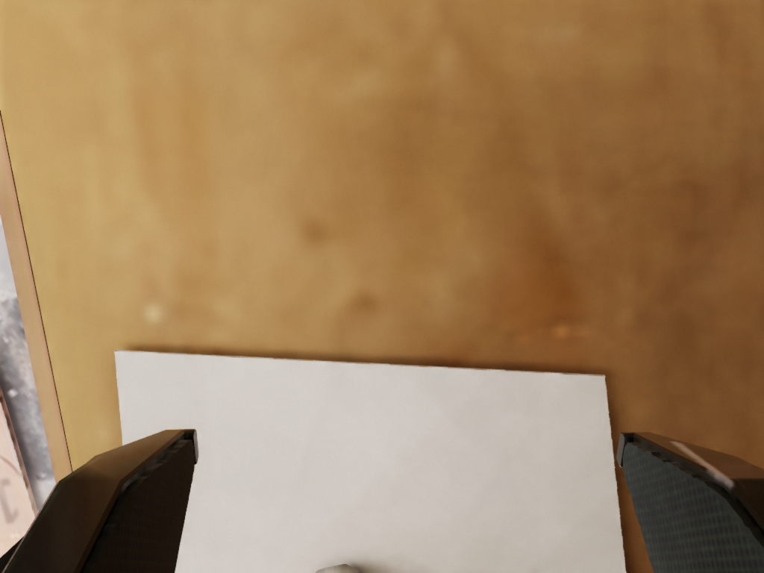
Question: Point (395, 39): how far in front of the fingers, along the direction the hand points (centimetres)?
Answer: 8.6 centimetres

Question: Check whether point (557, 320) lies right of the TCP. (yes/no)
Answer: yes

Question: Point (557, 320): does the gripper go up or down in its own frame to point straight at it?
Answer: down

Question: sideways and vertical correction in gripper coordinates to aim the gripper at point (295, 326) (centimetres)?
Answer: left 2.6 centimetres and down 1.2 centimetres

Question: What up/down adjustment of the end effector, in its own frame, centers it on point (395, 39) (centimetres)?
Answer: up 5.8 centimetres

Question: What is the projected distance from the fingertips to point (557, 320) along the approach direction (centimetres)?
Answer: 7.2 centimetres

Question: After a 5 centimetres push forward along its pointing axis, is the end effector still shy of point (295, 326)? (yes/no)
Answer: yes

